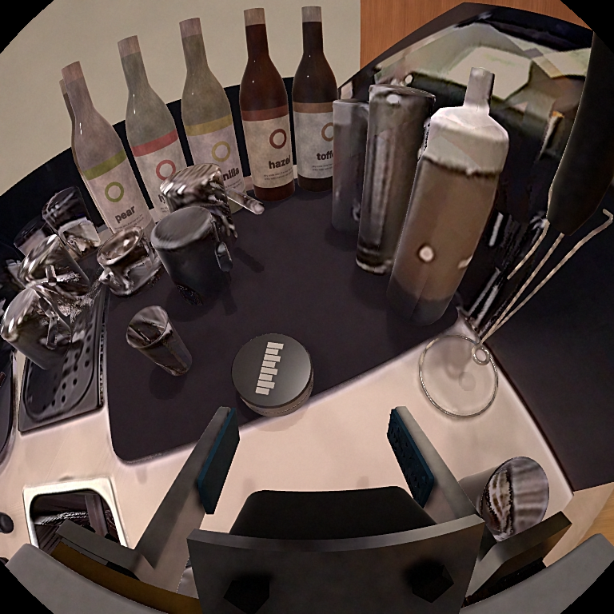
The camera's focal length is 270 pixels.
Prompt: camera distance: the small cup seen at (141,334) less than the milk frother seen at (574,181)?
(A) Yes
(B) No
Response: B

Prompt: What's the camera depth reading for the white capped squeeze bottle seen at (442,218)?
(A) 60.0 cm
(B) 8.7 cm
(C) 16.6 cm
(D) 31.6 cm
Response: C

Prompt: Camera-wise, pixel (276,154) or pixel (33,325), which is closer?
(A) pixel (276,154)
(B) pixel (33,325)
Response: B

